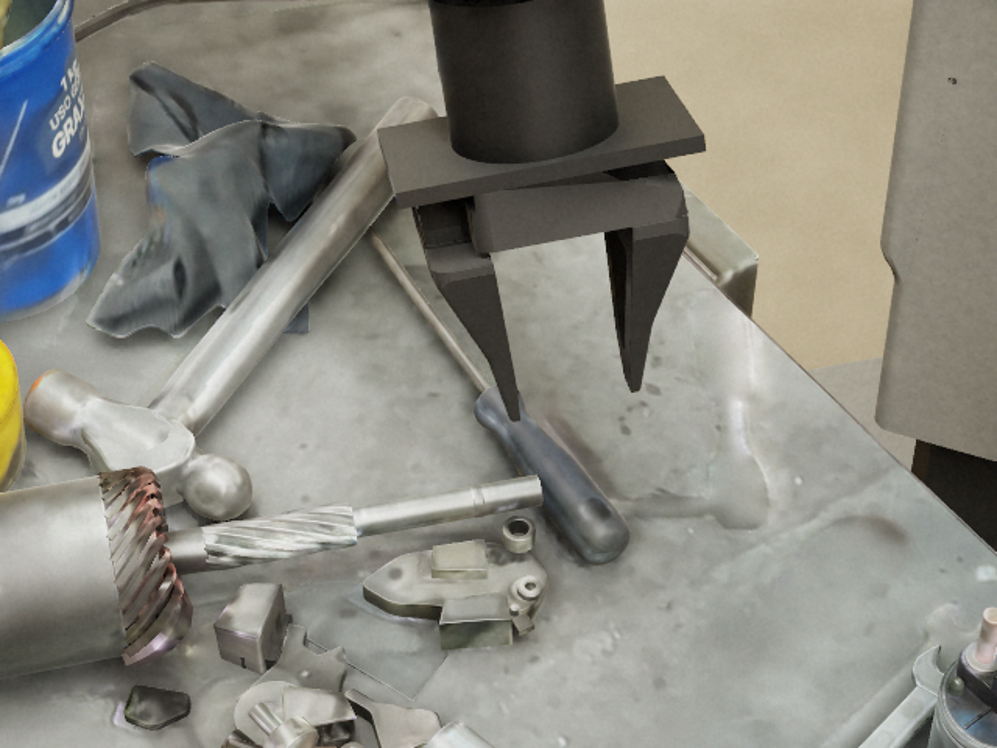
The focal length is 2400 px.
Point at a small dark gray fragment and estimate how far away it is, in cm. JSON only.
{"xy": [167, 711], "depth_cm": 92.6}
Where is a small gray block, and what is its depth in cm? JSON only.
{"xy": [260, 605], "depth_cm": 93.5}
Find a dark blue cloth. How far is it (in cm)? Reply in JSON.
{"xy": [159, 290], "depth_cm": 104.0}
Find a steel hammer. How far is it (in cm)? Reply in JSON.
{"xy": [338, 225], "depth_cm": 107.6}
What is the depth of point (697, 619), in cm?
95.7
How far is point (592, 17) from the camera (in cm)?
77.1
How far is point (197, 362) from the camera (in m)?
1.02
